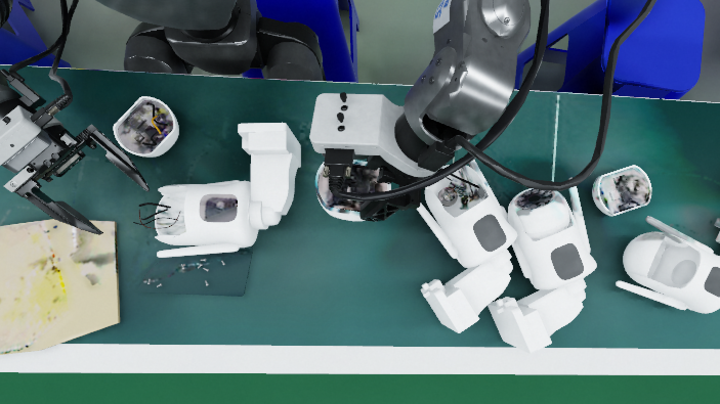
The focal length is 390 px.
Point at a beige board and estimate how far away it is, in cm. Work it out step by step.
Pixel: (25, 312)
Edges: (45, 219), (51, 346)
Size in the image = √((51 − 45)² + (346 − 219)²) = 127 px
Real size ≈ 17.5 cm
Depth = focal length × real size ÷ size in the image = 390 × 17.5 ÷ 127 = 53.7 cm
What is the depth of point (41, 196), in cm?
40.9
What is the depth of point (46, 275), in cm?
53.3
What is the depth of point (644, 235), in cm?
54.5
